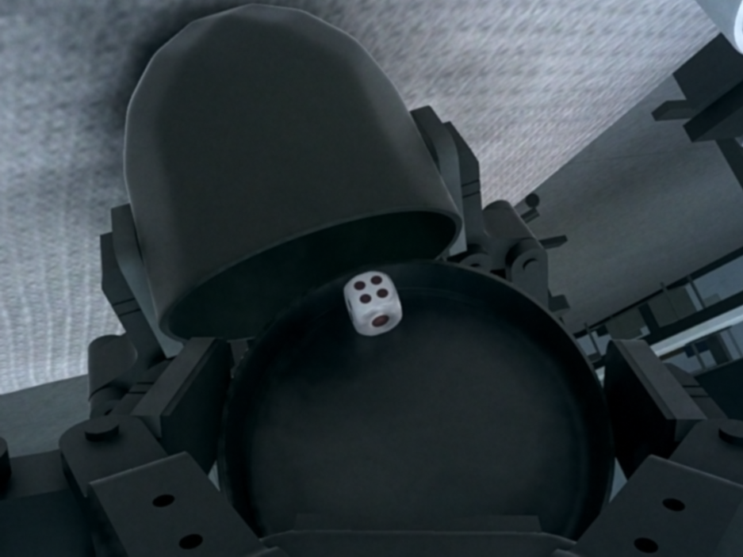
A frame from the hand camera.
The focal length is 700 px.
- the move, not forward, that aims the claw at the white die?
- 0.5 inches left, 0.6 inches up
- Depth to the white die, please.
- 6.3 inches
